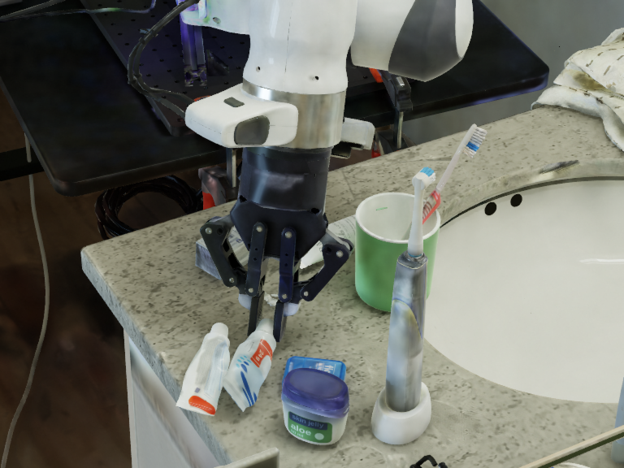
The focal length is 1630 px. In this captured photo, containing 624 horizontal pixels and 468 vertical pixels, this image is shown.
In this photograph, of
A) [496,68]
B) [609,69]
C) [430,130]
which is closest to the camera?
[609,69]

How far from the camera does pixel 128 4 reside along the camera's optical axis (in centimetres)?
200.6

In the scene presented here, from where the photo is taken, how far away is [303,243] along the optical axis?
54.79 inches

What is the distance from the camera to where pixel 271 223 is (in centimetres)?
139.3

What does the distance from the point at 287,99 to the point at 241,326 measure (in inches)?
9.71

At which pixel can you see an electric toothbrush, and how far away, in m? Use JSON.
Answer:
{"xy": [406, 357], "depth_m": 1.315}

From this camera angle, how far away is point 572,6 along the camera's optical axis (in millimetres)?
2566

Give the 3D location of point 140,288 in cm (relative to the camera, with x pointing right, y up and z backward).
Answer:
(-16.0, -5.1, -151.4)

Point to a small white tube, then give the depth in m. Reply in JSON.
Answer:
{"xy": [205, 374], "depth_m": 1.403}

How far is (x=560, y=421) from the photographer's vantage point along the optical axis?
138.3 centimetres

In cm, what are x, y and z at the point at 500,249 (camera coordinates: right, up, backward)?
(19.7, -1.6, -170.5)

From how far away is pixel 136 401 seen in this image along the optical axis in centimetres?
164.3

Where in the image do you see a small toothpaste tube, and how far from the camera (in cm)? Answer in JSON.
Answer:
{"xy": [249, 354], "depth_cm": 139.4}

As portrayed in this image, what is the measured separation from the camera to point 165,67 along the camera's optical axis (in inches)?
74.35

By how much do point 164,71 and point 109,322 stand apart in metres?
0.98

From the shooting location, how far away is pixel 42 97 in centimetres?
185.9

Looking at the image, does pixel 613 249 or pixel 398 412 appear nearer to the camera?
pixel 398 412

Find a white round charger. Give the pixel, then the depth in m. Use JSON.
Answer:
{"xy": [392, 431], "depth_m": 1.348}

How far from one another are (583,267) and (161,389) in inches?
18.68

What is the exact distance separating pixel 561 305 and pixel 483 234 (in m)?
0.11

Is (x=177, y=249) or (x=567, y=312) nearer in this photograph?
(x=177, y=249)
